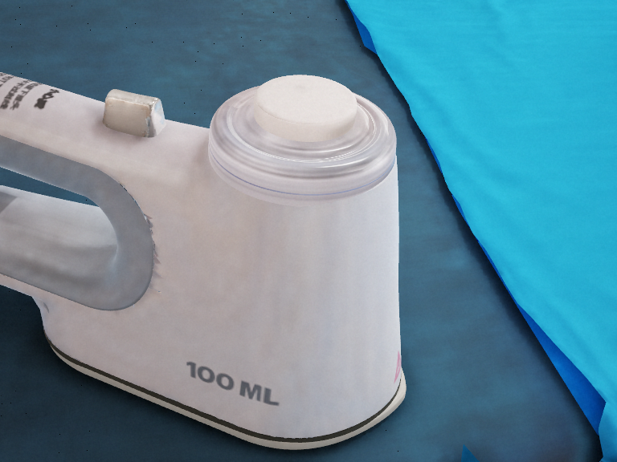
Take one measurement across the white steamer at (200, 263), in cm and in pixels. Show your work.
Actual size ≈ 9.6 cm
Endpoints: (193, 418), (208, 128)
Size in the image = √((208 − 193)² + (418 − 128)²) = 290 px
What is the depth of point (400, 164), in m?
0.47
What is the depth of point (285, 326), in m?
0.30
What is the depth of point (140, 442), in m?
0.33
